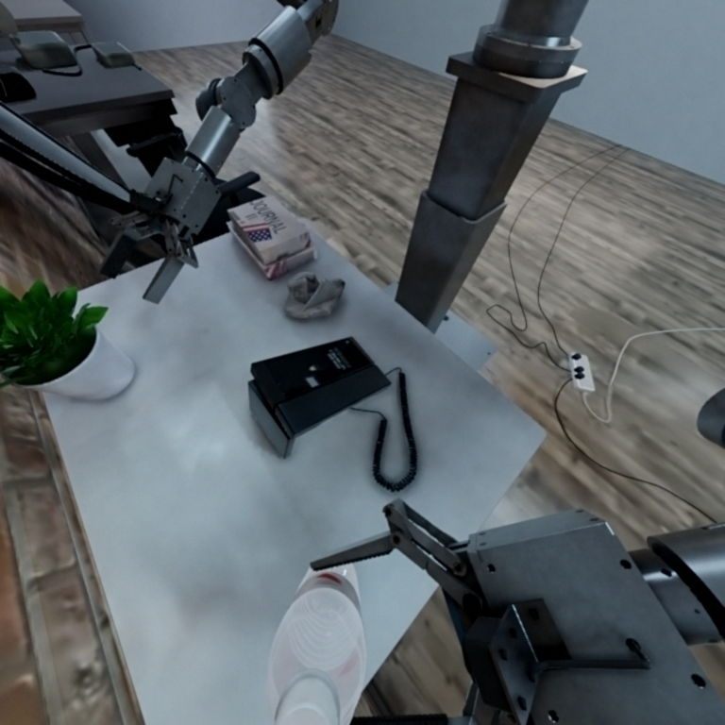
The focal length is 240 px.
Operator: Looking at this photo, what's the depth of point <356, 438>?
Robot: 389 mm
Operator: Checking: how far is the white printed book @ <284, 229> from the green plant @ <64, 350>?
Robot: 414 mm
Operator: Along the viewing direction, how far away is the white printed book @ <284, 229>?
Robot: 523 mm
